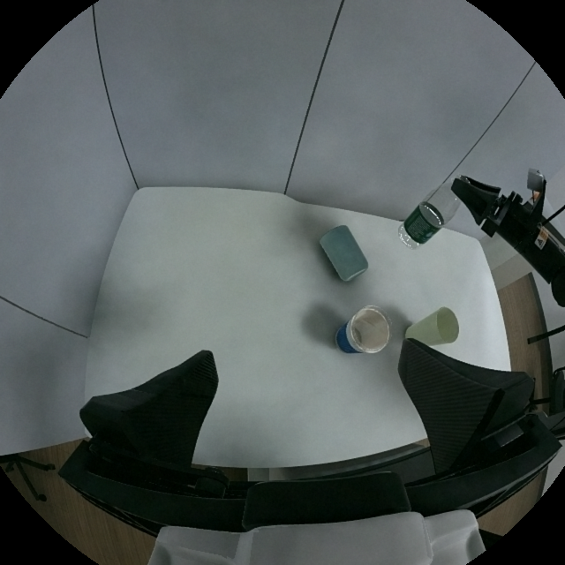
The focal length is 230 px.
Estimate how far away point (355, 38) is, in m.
0.207
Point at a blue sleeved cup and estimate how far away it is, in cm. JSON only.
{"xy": [346, 335], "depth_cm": 37.4}
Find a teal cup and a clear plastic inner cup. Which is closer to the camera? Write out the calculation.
Teal cup: at (343, 259), depth ≈ 44.7 cm
Clear plastic inner cup: at (376, 328), depth ≈ 39.3 cm
Comparison: 39.3 < 44.7
Answer: clear plastic inner cup
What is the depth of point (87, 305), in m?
0.345
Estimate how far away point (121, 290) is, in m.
0.400
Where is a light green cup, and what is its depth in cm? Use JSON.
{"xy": [426, 328], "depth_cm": 38.8}
